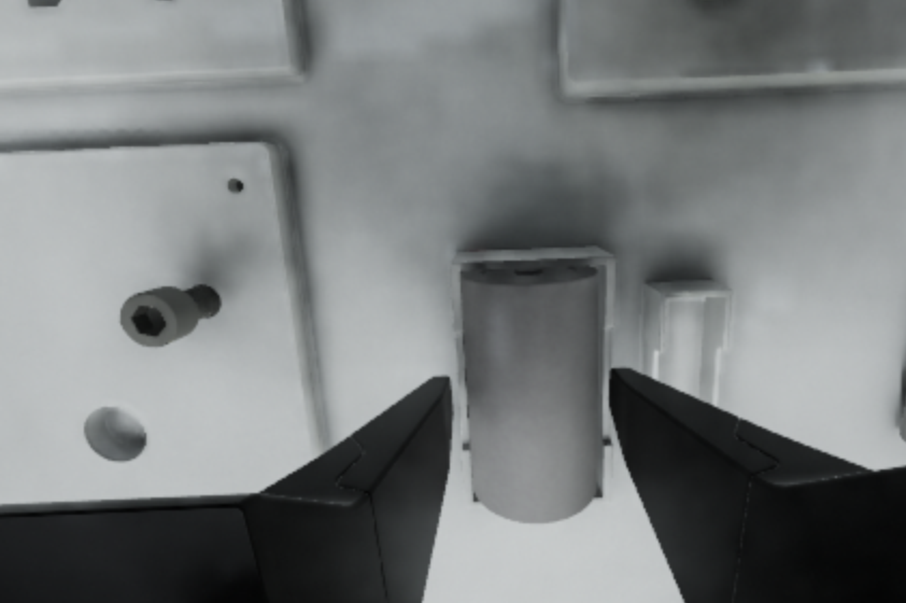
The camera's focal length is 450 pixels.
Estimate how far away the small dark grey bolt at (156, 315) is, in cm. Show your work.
True size ≈ 2.2 cm
Endpoints: (125, 332), (212, 288)
Size in the image = sqrt((212 - 125)^2 + (332 - 288)^2) = 97 px
Distance from the camera = focal length * true size / size in the image = 450 * 2.2 / 97 = 10.2 cm
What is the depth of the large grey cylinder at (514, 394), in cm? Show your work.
True size ≈ 3.1 cm
Endpoints: (467, 394), (597, 394)
Size in the image = 597 - 467 = 130 px
Distance from the camera = focal length * true size / size in the image = 450 * 3.1 / 130 = 10.7 cm
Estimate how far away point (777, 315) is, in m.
0.13
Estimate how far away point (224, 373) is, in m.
0.12
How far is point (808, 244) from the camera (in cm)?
12.4
